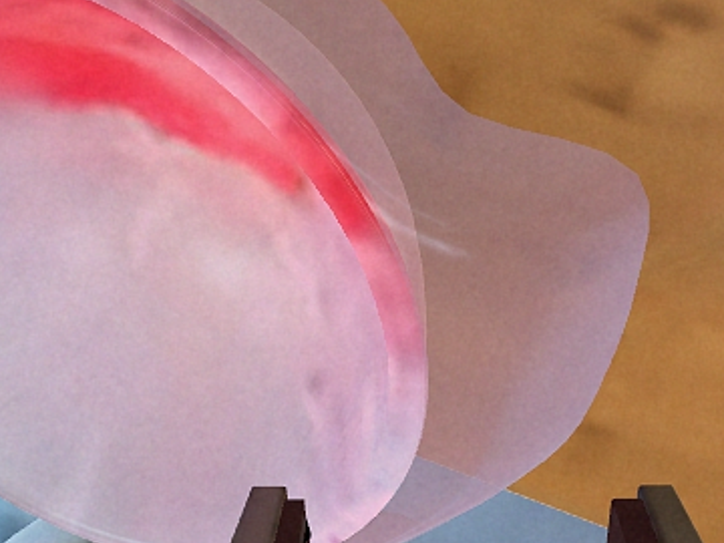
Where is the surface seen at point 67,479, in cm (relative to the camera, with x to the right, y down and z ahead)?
(-6.6, 4.7, 20.4)

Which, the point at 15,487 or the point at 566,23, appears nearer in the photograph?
the point at 566,23

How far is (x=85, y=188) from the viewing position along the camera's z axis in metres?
0.213

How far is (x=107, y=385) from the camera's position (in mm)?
215

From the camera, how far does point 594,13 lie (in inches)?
6.76

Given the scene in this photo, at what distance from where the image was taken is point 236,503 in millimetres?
193

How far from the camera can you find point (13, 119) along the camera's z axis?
198 millimetres

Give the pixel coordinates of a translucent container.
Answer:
[27, 236]

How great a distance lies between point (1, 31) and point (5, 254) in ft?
0.180

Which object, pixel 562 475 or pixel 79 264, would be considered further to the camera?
pixel 562 475

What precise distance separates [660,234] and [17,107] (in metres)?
0.140

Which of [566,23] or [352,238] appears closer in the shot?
[352,238]

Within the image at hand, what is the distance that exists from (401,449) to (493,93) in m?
0.079

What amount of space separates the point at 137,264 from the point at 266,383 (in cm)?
4.4

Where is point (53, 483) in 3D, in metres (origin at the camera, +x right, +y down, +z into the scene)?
(-0.069, 0.048, 0.202)

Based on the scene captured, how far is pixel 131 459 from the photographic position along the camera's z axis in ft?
0.680

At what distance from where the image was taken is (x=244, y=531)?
0.275 feet

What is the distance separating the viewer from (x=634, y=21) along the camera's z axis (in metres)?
0.170
